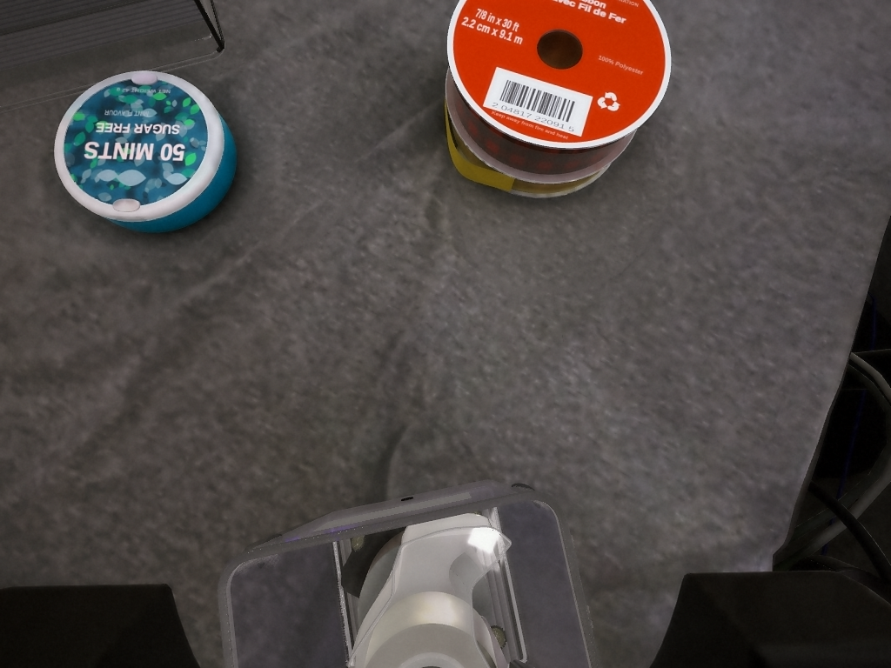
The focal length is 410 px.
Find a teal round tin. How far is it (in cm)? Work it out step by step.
Position in the image: (123, 137)
Edges: (110, 220), (183, 80)
Span in the image = sqrt((183 - 110)^2 + (220 - 80)^2) = 158 px
True span: about 7.7 cm
Distance from the camera = focal length * true span / span in the image = 410 * 7.7 / 158 = 20.0 cm
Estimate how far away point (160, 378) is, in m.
0.19
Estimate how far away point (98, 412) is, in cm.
18.9
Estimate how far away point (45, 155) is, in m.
0.21
